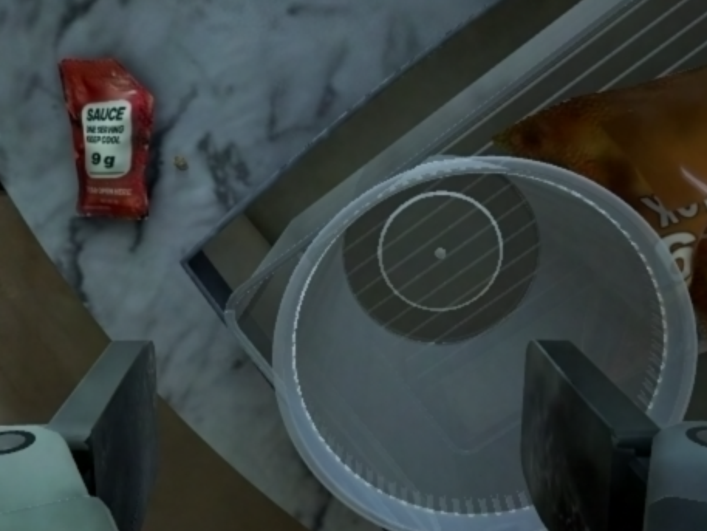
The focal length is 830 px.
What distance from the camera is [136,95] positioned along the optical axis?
1.158ft

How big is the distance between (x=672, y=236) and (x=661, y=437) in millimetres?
194

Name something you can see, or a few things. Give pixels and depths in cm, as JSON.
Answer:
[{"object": "red sachet", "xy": [126, 112], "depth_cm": 35.3}]

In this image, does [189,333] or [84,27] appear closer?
[84,27]

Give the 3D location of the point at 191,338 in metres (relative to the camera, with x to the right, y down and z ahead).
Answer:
(-0.077, 0.034, 0.386)

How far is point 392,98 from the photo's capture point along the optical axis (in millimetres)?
355

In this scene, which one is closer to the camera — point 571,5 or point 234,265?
point 234,265

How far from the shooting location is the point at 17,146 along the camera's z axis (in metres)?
0.36

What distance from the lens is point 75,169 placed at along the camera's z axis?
367mm

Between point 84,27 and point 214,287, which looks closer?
point 214,287

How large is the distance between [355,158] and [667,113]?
12.8cm

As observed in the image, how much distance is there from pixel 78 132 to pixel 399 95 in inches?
5.61

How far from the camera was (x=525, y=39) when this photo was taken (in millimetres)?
348

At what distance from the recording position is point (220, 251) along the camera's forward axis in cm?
30.0

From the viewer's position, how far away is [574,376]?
11.1cm

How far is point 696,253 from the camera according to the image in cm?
30.6

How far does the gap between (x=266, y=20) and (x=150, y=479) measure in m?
0.27

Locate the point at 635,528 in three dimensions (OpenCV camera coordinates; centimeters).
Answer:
(3.1, 2.9, 9.3)
